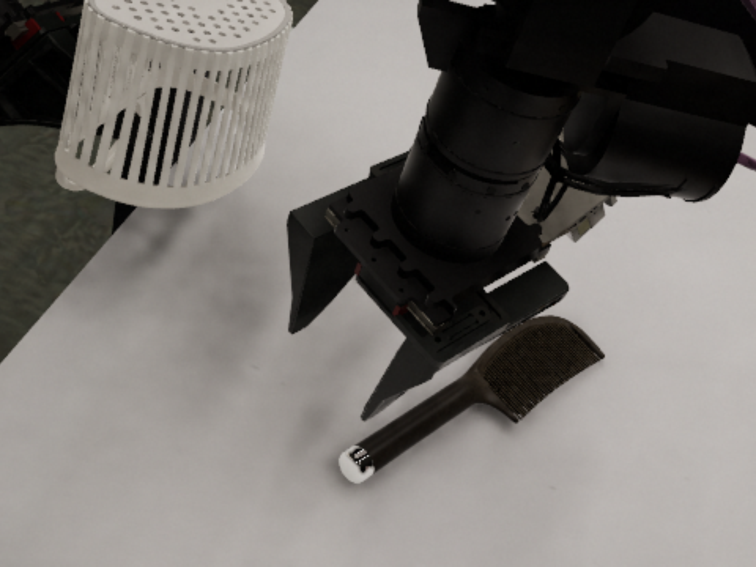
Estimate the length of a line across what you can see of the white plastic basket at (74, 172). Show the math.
Physical size ≈ 11.1 cm
Edge pixels: (70, 76), (270, 114)
Size in the image = √((270 - 70)² + (114 - 76)²) = 204 px
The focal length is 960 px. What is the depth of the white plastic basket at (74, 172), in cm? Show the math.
Distance = focal length · physical size / size in the image = 960 · 11.1 / 204 = 52.2 cm
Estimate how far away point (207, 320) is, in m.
0.574
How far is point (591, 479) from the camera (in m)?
0.589
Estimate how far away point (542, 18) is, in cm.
33.7
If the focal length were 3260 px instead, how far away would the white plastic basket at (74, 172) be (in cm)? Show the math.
Distance = focal length · physical size / size in the image = 3260 · 11.1 / 204 = 177.4 cm
